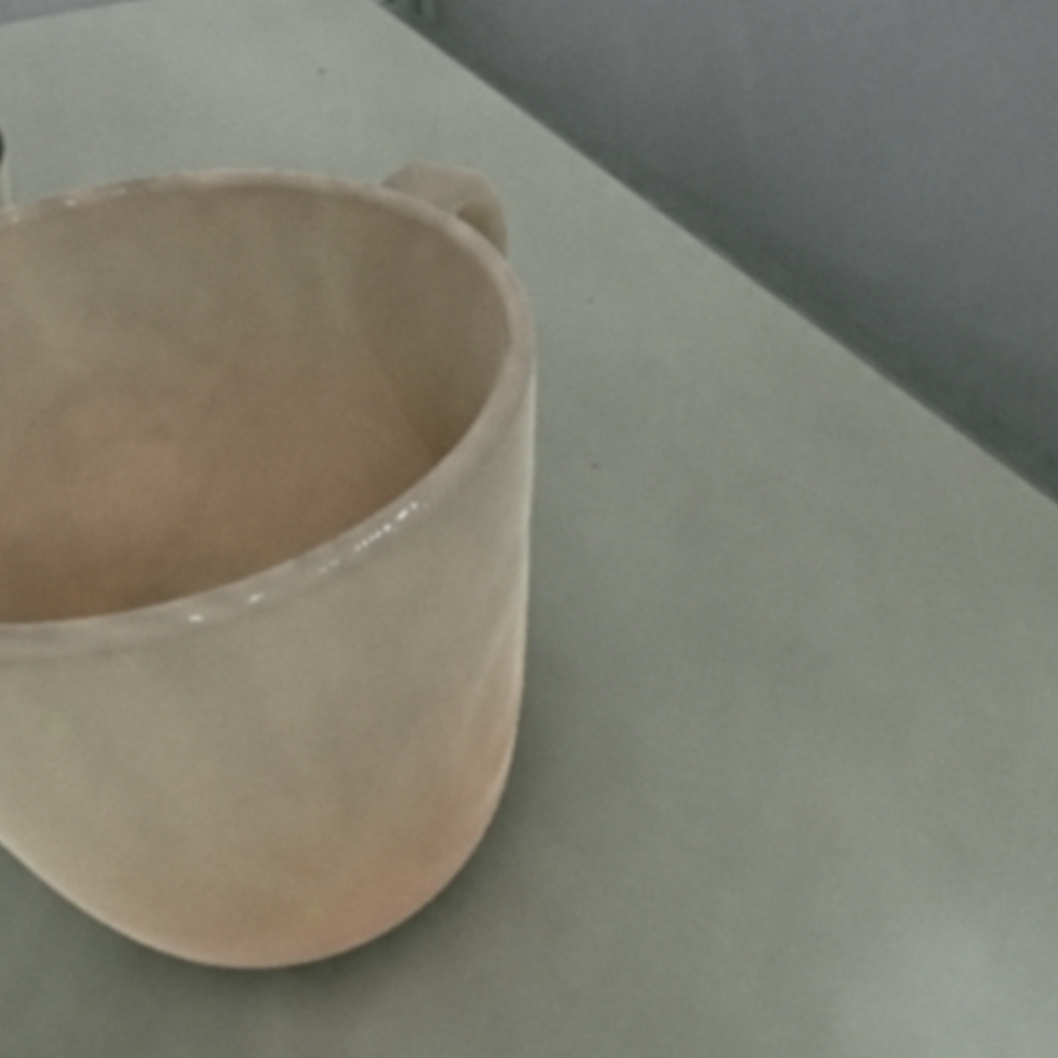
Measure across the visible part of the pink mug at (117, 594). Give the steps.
Actual span ≈ 10.2 cm
Edges: (117, 180), (117, 928)
Apparent span = 928 − 180 = 748 px
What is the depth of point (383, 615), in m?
0.077
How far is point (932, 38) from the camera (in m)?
0.260
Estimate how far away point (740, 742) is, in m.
0.158
